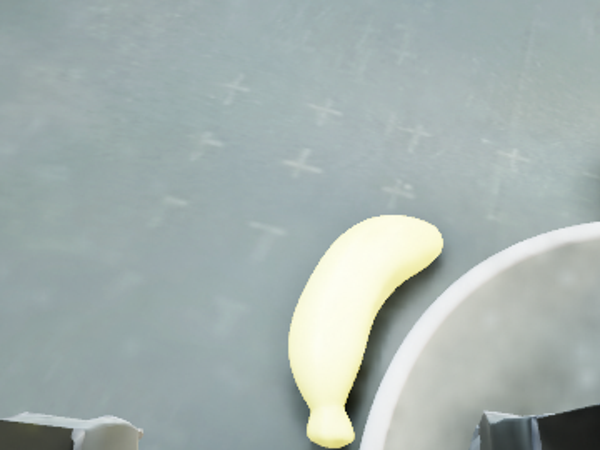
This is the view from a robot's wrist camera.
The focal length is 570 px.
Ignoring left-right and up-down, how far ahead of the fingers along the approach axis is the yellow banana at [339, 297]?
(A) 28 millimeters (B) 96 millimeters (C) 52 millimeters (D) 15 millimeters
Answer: (B)
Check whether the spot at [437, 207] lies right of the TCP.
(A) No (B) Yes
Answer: (B)
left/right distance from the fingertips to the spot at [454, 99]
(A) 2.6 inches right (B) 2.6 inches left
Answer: (A)
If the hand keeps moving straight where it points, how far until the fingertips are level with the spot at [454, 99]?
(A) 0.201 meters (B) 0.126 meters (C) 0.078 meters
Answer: (A)
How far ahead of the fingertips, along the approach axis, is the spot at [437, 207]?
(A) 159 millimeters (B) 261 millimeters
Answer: (A)
